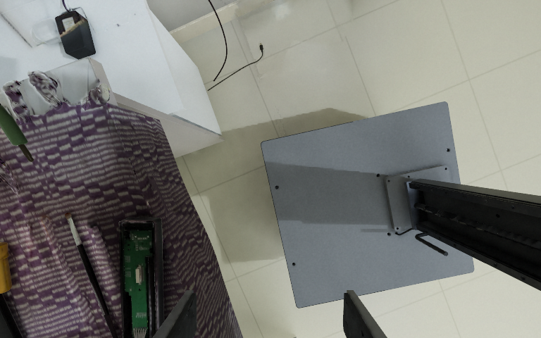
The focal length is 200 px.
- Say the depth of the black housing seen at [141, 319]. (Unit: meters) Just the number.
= 0.209
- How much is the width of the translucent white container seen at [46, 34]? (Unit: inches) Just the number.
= 1.8
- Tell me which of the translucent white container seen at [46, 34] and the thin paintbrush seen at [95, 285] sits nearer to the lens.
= thin paintbrush
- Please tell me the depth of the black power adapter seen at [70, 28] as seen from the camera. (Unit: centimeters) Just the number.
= 40.7
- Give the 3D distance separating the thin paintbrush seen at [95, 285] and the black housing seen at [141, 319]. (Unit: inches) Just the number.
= 2.5
